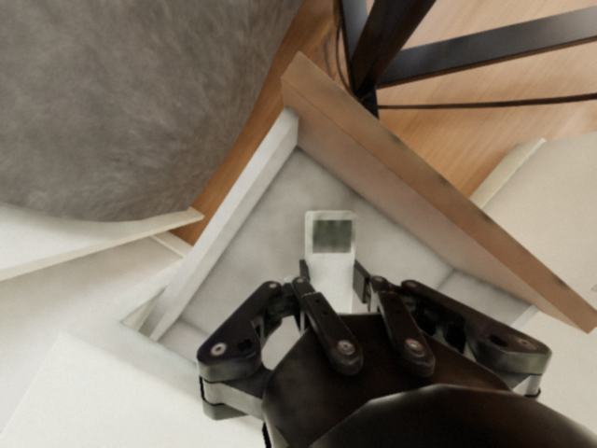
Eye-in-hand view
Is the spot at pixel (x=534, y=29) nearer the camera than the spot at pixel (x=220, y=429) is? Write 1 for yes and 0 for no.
0
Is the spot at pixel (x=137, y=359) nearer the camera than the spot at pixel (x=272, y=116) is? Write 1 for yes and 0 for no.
1
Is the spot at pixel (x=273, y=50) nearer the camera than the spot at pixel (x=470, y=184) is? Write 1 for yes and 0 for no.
1
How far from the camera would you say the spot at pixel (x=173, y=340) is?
About 193 millimetres.
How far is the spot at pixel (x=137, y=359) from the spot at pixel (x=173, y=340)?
About 117 millimetres.
